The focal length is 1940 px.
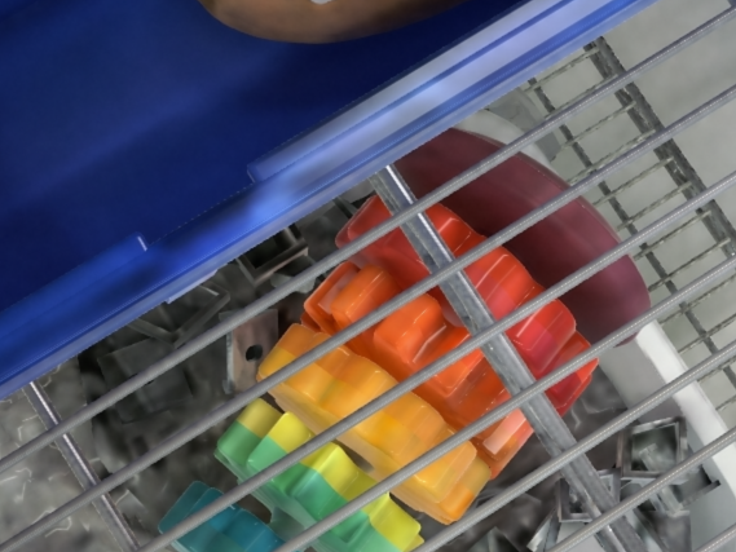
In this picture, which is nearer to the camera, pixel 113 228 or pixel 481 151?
pixel 113 228

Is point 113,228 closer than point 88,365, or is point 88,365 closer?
point 113,228

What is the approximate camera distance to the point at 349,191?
1043 millimetres

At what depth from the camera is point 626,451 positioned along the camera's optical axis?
0.961 metres

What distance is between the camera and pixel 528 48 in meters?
0.409

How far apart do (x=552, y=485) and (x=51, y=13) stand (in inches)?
21.80

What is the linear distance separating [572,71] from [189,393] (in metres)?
0.437

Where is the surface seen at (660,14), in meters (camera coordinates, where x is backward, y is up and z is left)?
(-1.311, 0.177, -0.198)

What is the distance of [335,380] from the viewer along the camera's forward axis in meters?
0.890

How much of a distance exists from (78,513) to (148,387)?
72 mm

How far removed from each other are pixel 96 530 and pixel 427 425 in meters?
0.198

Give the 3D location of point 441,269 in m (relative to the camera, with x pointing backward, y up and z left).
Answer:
(-0.537, 0.002, -0.020)

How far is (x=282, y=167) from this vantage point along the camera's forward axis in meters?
0.401

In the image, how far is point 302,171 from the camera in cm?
40.0

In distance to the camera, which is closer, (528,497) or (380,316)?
(380,316)

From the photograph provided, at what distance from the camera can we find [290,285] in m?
0.533

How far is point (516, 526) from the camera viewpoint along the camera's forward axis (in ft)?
3.347
